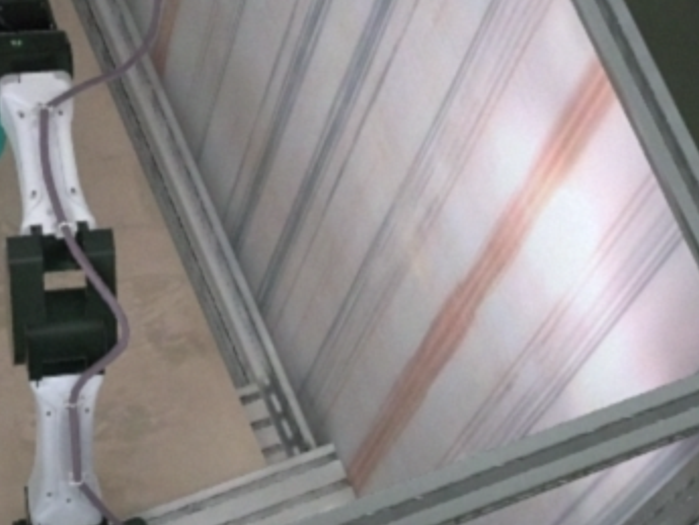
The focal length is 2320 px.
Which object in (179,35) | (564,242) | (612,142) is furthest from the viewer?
(179,35)

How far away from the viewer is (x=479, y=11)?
1684mm

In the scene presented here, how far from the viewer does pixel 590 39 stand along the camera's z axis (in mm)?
1533

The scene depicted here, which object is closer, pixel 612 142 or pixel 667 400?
pixel 667 400

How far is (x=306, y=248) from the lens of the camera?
2253 millimetres

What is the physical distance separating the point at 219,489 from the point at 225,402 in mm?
93

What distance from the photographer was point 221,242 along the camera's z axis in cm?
249.2

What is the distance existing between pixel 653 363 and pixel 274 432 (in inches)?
33.83

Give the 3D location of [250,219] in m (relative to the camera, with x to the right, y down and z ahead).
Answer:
(-0.103, -0.044, 2.406)

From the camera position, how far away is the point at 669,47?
350.9 cm

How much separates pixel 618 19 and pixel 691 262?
0.174 m

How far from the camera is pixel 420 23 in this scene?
1.801 m

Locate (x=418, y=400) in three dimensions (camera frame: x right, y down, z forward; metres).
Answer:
(0.062, 0.124, 2.081)

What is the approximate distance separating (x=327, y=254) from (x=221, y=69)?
25.2cm

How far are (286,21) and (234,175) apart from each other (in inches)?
13.52

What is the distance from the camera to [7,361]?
2348mm

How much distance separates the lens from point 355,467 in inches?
91.65

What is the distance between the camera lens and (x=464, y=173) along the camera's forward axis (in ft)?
5.942

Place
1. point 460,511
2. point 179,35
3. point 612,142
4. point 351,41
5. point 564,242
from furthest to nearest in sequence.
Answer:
point 179,35
point 351,41
point 564,242
point 612,142
point 460,511

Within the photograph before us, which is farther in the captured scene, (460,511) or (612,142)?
(612,142)

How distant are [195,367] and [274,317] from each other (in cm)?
10.9

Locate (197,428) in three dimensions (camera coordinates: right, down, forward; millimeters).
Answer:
(-155, 169, 2357)
